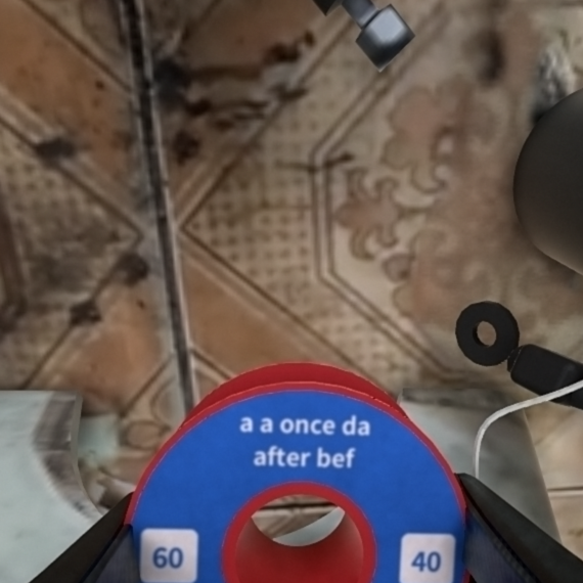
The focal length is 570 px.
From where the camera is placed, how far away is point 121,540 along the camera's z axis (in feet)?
0.25

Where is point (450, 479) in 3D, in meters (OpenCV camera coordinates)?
(0.024, 0.028, 0.082)

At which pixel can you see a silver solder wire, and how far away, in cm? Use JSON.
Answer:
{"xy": [498, 414], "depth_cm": 10.3}

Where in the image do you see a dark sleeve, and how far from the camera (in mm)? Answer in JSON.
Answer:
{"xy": [576, 184], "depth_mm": 185}

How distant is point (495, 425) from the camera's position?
242 mm

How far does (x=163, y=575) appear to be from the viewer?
82mm

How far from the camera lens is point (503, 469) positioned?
0.714 feet

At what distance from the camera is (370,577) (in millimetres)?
82

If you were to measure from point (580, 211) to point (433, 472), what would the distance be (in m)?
0.14

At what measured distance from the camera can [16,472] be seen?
22.1cm

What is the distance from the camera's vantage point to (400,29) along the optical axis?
7.26 inches

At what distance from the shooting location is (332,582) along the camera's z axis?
0.291ft

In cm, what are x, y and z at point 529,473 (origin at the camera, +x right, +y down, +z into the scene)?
(9.7, 7.4, 21.9)
